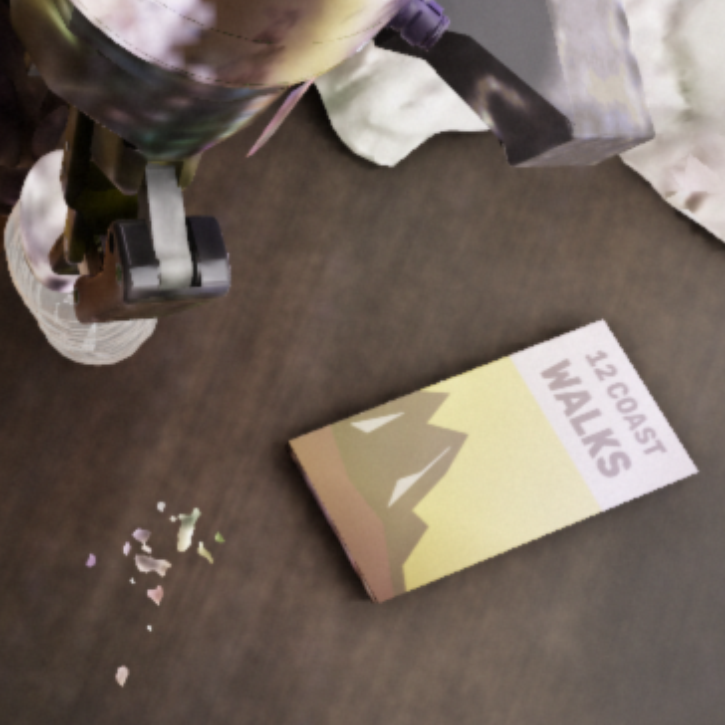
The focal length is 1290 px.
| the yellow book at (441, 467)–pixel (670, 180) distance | 20.5 cm |
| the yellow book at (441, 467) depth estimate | 64.8 cm |
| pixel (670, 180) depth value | 70.6 cm |
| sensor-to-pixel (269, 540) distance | 65.0 cm |
